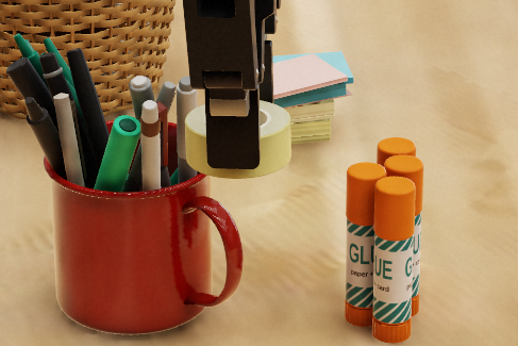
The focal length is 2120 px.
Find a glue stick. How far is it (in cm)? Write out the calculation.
Location: (391, 330)
Edges: (373, 287), (411, 288)
Size in pixels = sqrt((411 - 373)^2 + (288 - 287)^2) = 38 px
Real size ≈ 1.8 cm
Depth = focal length * real size / size in pixels = 2120 * 1.8 / 38 = 100.4 cm
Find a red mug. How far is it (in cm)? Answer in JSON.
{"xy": [144, 234], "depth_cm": 102.2}
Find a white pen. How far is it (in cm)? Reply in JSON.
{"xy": [70, 128], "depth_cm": 101.7}
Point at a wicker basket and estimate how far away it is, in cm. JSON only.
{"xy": [153, 48], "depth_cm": 128.1}
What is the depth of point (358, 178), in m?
1.021
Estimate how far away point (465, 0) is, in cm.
145.1
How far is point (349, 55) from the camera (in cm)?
136.5
